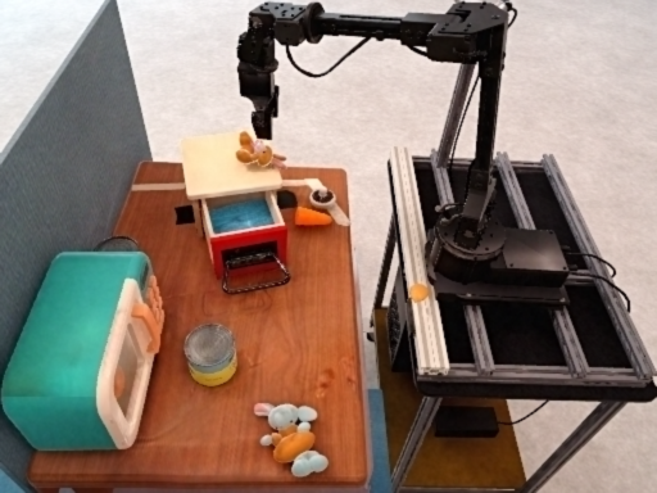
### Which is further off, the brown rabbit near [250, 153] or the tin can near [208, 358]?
The brown rabbit.

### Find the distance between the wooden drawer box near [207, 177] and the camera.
~0.84 m.

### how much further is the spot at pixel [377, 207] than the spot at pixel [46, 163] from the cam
~1.28 m.

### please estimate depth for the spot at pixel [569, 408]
~1.43 m.

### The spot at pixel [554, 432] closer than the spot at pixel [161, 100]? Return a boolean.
True

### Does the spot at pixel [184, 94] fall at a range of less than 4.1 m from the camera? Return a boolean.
True

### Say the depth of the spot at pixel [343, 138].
~2.22 m.

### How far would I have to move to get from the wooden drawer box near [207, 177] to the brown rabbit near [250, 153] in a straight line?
~0.08 m.

